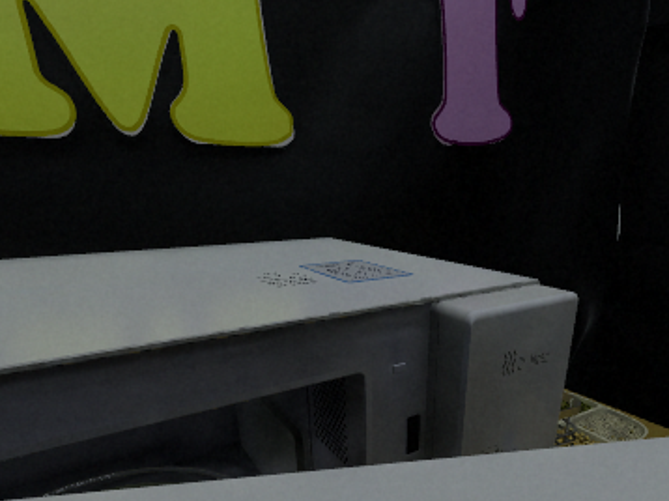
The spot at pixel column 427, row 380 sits 22.6 centimetres from the camera.
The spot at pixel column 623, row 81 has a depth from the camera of 94.4 centimetres.
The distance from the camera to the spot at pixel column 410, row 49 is 74.4 centimetres.
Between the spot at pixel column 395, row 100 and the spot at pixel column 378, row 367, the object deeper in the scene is the spot at pixel column 395, row 100.
